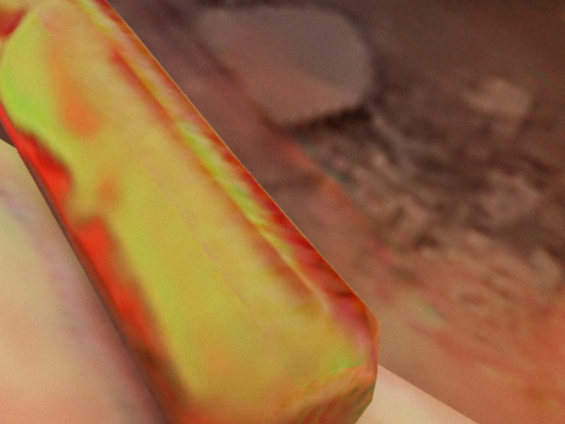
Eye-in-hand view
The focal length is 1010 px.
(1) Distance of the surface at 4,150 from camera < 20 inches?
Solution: Yes
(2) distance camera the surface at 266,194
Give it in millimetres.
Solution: 143
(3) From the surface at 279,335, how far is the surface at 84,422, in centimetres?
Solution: 4.1
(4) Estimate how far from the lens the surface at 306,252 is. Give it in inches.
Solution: 5.2
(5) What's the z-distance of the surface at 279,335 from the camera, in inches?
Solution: 4.8
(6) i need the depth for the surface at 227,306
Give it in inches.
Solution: 4.9
